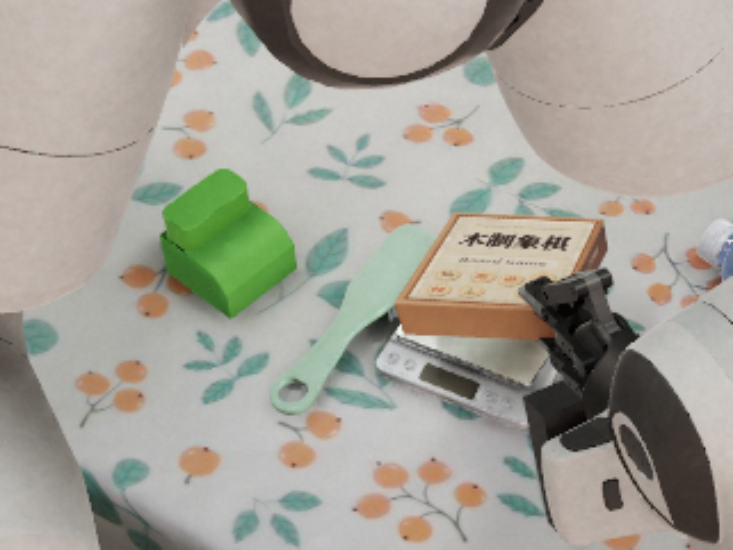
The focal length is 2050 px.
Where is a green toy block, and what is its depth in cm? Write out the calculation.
Position in the image: (229, 238)
Opposite edges: (180, 194), (262, 296)
Size in pixels = sqrt((262 - 180)**2 + (296 - 194)**2) = 131 px
Real size ~ 8.6 cm
Distance = focal length * real size / size in pixels = 2050 * 8.6 / 131 = 134.6 cm
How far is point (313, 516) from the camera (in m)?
1.276
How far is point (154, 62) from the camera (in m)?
0.743
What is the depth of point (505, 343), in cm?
134.7
